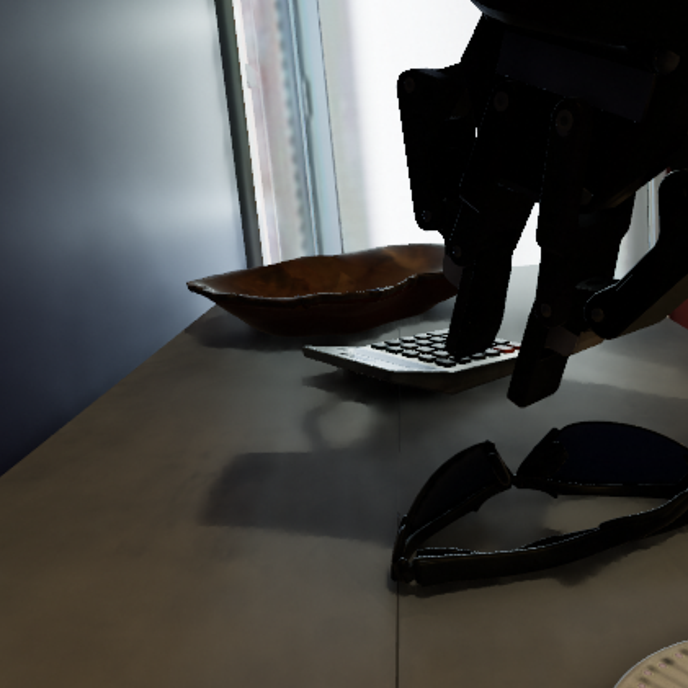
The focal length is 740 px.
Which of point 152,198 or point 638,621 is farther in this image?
point 152,198

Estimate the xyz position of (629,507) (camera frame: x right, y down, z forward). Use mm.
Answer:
(119, 68, 313)

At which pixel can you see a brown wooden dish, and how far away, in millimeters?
(259, 303), 603 millimeters

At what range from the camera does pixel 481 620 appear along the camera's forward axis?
250mm

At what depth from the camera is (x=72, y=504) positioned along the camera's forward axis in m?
0.369

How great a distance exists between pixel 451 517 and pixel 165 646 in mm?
123

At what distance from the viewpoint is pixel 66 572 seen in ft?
1.001

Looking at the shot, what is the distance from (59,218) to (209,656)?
0.397 metres

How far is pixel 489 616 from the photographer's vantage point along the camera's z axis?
25.1 cm

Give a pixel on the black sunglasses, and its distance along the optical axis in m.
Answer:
[569,468], 0.322 m

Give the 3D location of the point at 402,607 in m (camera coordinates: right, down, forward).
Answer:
(0.020, 0.091, 0.261)

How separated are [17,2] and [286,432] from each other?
35.6cm

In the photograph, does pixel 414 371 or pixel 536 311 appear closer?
pixel 536 311

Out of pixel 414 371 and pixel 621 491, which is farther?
pixel 414 371

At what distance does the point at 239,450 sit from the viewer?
0.417 m

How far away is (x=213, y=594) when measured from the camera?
0.280 m

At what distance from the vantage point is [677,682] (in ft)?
0.669

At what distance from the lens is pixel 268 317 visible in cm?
63.8

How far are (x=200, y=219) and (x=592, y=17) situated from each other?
83.3 centimetres
